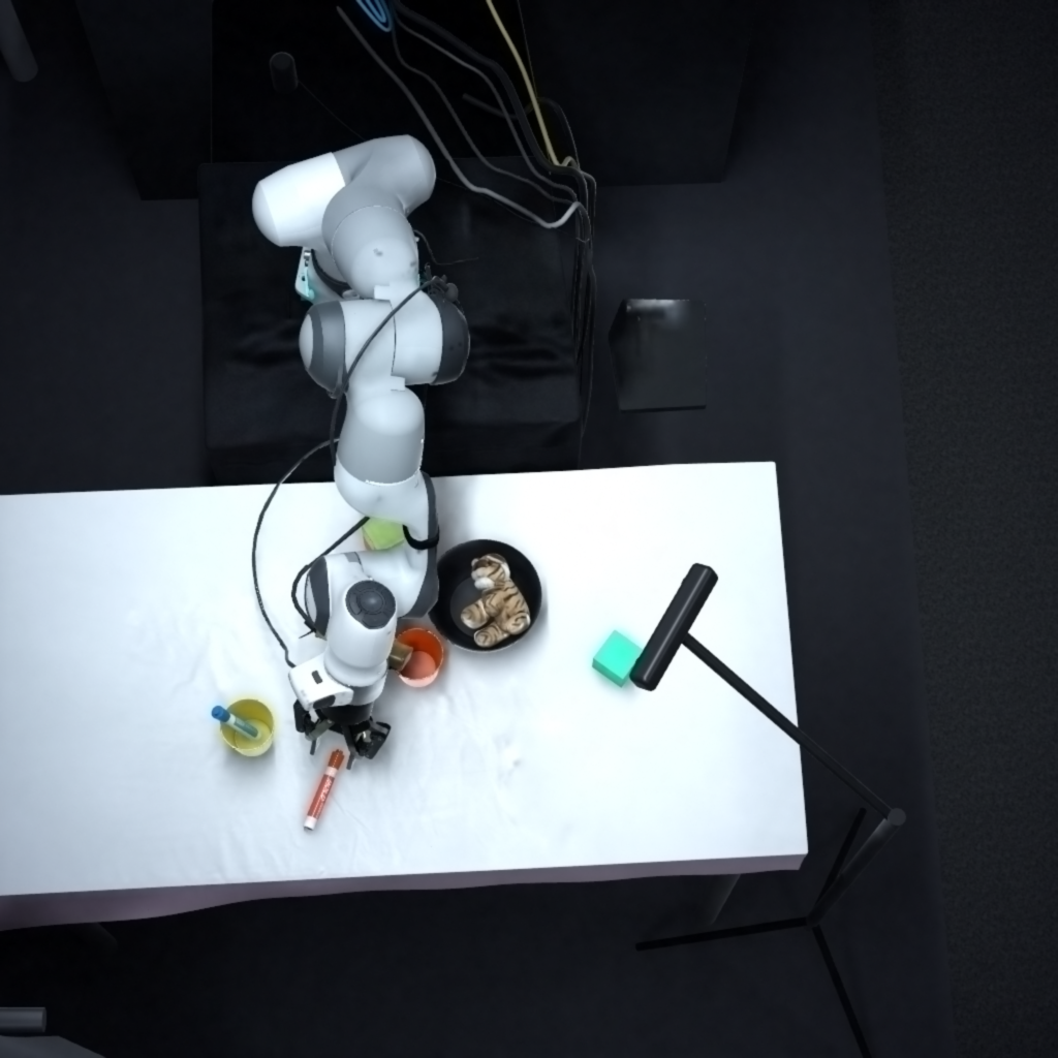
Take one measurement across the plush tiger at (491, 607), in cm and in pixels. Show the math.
Actual span ≈ 12.5 cm
Edges: (471, 563), (506, 638)
Apparent span = √((506 - 471)² + (638 - 563)²) = 83 px
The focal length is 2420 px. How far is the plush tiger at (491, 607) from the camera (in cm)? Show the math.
Depth = focal length · actual span / apparent span = 2420 · 12.5 / 83 = 364.5 cm
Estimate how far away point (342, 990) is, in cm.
435.0
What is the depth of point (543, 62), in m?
4.34
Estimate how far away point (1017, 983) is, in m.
4.37
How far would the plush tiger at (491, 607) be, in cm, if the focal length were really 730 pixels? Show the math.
Depth = focal length · actual span / apparent span = 730 · 12.5 / 83 = 109.9 cm
